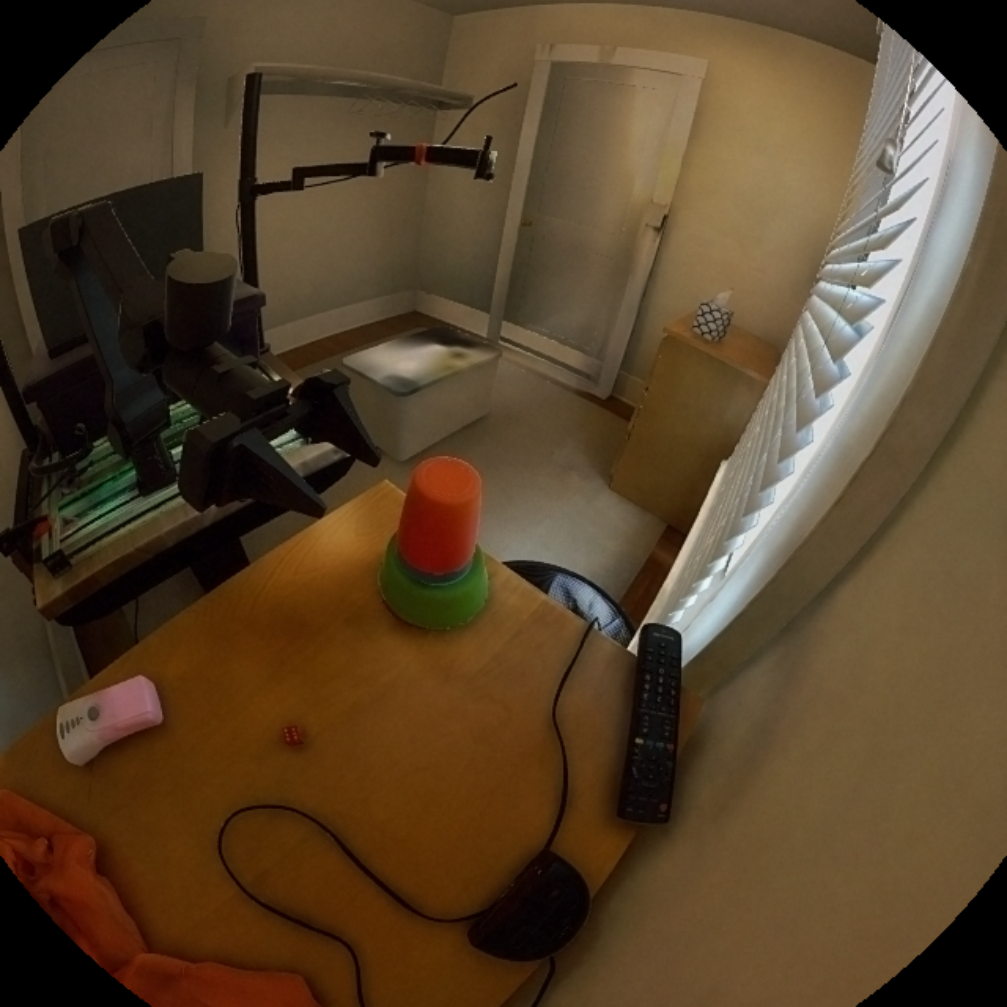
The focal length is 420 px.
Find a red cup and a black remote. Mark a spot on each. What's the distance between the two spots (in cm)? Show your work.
Red cup: at (452, 491), depth ≈ 33.0 cm
Black remote: at (652, 696), depth ≈ 36.2 cm
Difference in the image plane ≈ 26.8 cm
Depth difference = 36.2 - 33.0 = 3.2 cm
Distance = √(difference in the image plane² + depth difference²) = √(26.8² + 3.2²) = 27.0 cm
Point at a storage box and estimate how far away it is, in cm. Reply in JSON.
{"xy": [471, 387], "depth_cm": 185.8}
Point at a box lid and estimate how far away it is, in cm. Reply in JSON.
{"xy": [387, 370], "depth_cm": 160.3}
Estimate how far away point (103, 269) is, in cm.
22.7
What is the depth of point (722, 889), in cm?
14.9
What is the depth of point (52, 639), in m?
0.691
